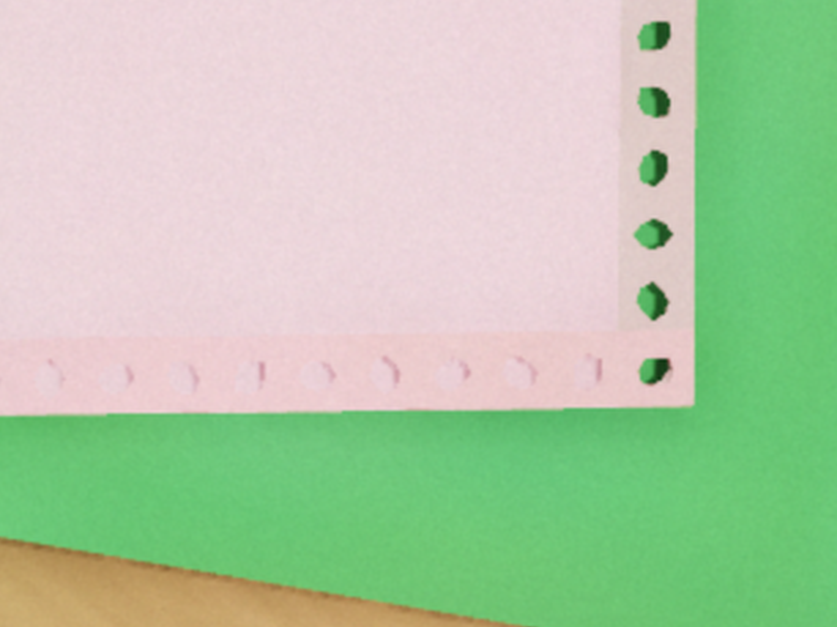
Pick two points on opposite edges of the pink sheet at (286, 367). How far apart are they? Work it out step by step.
Actual span: about 1.1 cm
Edge pixels: (286, 334), (287, 410)
Span in pixels = sqrt((287 - 286)^2 + (410 - 334)^2) = 76 px
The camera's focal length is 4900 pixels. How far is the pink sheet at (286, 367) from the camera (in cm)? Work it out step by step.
Distance = focal length * actual span / span in pixels = 4900 * 1.1 / 76 = 70.9 cm
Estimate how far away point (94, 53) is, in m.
0.73
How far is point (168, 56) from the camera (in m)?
0.73
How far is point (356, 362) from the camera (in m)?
0.71
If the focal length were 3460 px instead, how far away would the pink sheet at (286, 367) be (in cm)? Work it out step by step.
Distance = focal length * actual span / span in pixels = 3460 * 1.1 / 76 = 50.1 cm
